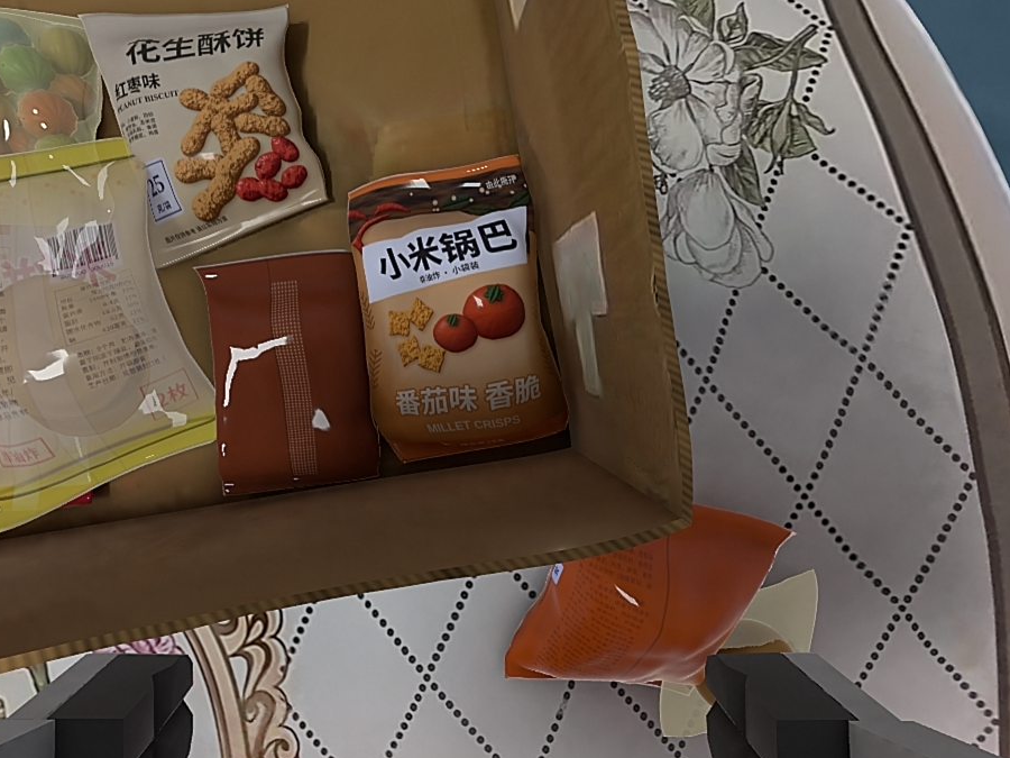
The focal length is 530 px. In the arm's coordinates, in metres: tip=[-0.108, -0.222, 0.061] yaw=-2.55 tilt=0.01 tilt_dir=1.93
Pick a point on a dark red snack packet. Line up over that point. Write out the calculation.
Dark red snack packet: pixel (267, 350)
Spot straight below the gripper: (448, 477)
Gap right in the picture ≈ -0.068 m
Gap up in the picture ≈ 0.054 m
Picture right, in the arm's axes = (cos(yaw), sin(yaw)) = (cos(-2.55), sin(-2.55)) = (-0.830, -0.558)
Picture up, in the arm's axes = (-sin(yaw), cos(yaw)) = (0.558, -0.830)
Move = gap right * picture right + gap up * picture up = -0.068 * (-0.830, -0.558) + 0.054 * (0.558, -0.830) = (0.087, -0.007) m
Target = tip + move = (-0.108, -0.222) + (0.087, -0.007) = (-0.021, -0.229) m
Length of the move = sqrt(0.087^2 + (-0.007)^2) = 0.087 m
Lined up before moving (within 0.02 m)? 0.087 >= 0.02, so no
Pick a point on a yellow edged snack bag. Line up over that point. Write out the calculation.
Yellow edged snack bag: pixel (74, 386)
Spot straight below the gripper: (448, 477)
Gap right in the picture ≈ -0.124 m
Gap up in the picture ≈ 0.043 m
Picture right, in the arm's axes = (cos(yaw), sin(yaw)) = (cos(-2.55), sin(-2.55)) = (-0.830, -0.558)
Picture up, in the arm's axes = (-sin(yaw), cos(yaw)) = (0.558, -0.830)
Move = gap right * picture right + gap up * picture up = -0.124 * (-0.830, -0.558) + 0.043 * (0.558, -0.830) = (0.127, 0.034) m
Target = tip + move = (-0.108, -0.222) + (0.127, 0.034) = (0.019, -0.188) m
Length of the move = sqrt(0.127^2 + 0.034^2) = 0.131 m
Lined up before moving (within 0.02 m)? 0.131 >= 0.02, so no
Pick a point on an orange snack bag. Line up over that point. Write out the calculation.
Orange snack bag: pixel (409, 247)
Spot straight below the gripper: (448, 477)
Gap right in the picture ≈ -0.014 m
Gap up in the picture ≈ 0.092 m
Picture right, in the arm's axes = (cos(yaw), sin(yaw)) = (cos(-2.55), sin(-2.55)) = (-0.830, -0.558)
Picture up, in the arm's axes = (-sin(yaw), cos(yaw)) = (0.558, -0.830)
Move = gap right * picture right + gap up * picture up = -0.014 * (-0.830, -0.558) + 0.092 * (0.558, -0.830) = (0.063, -0.069) m
Target = tip + move = (-0.108, -0.222) + (0.063, -0.069) = (-0.045, -0.291) m
Length of the move = sqrt(0.063^2 + (-0.069)^2) = 0.093 m
Lined up before moving (within 0.02 m)? 0.093 >= 0.02, so no
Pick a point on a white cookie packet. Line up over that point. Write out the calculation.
White cookie packet: pixel (226, 179)
Spot straight below the gripper: (448, 477)
Gap right in the picture ≈ -0.084 m
Gap up in the picture ≈ 0.122 m
Picture right, in the arm's axes = (cos(yaw), sin(yaw)) = (cos(-2.55), sin(-2.55)) = (-0.830, -0.558)
Picture up, in the arm's axes = (-sin(yaw), cos(yaw)) = (0.558, -0.830)
Move = gap right * picture right + gap up * picture up = -0.084 * (-0.830, -0.558) + 0.122 * (0.558, -0.830) = (0.138, -0.054) m
Target = tip + move = (-0.108, -0.222) + (0.138, -0.054) = (0.030, -0.276) m
Length of the move = sqrt(0.138^2 + (-0.054)^2) = 0.148 m
Lined up before moving (within 0.02 m)? 0.148 >= 0.02, so no
